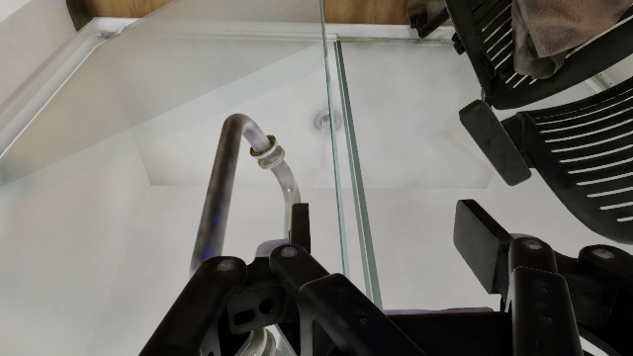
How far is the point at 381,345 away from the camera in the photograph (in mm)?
78

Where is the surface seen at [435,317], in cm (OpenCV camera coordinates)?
(2.9, 3.4, 9.5)

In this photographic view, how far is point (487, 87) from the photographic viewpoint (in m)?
0.872

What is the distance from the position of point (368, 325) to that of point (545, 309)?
4.1 centimetres

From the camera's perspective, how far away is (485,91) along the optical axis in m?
0.883

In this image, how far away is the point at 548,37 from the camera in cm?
76.6

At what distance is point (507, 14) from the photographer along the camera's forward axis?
2.586ft

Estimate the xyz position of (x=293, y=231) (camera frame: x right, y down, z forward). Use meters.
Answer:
(-0.008, 0.019, 0.137)

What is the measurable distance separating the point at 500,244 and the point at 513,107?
35.42 inches

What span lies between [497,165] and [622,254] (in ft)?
2.195

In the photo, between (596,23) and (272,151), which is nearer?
(272,151)

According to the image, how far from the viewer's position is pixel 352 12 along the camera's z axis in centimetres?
123.7

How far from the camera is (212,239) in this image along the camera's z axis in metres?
0.250

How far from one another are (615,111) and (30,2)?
132.4cm

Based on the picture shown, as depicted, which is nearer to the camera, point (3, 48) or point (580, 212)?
point (580, 212)

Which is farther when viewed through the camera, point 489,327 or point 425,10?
point 425,10

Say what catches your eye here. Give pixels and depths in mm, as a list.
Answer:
- black chair (493, 136): 680 mm

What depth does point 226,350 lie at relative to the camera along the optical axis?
0.112m
